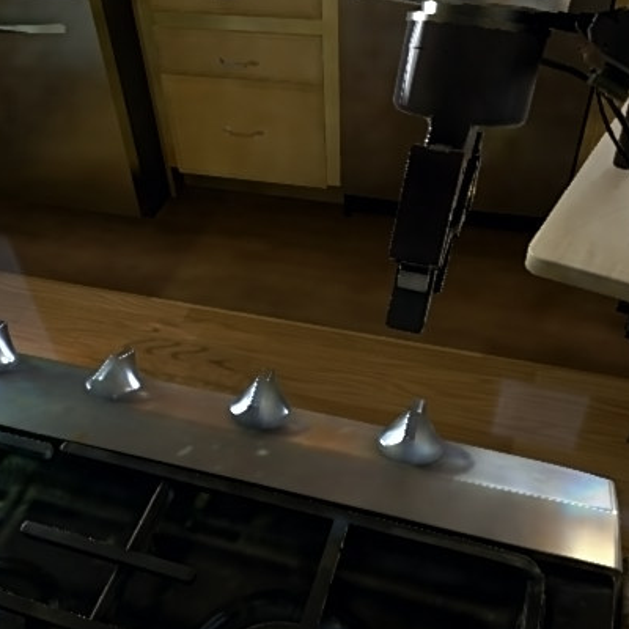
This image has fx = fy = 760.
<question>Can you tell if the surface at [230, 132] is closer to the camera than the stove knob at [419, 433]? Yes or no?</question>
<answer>no</answer>
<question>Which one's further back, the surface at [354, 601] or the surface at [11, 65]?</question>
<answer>surface at [11, 65]</answer>
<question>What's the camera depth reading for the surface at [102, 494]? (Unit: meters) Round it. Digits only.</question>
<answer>0.55</answer>
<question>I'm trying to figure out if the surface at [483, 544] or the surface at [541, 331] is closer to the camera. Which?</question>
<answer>surface at [483, 544]</answer>
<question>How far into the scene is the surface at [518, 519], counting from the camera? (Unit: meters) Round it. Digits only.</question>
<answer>0.49</answer>
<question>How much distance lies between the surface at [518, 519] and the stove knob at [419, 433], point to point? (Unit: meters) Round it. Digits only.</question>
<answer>0.09</answer>
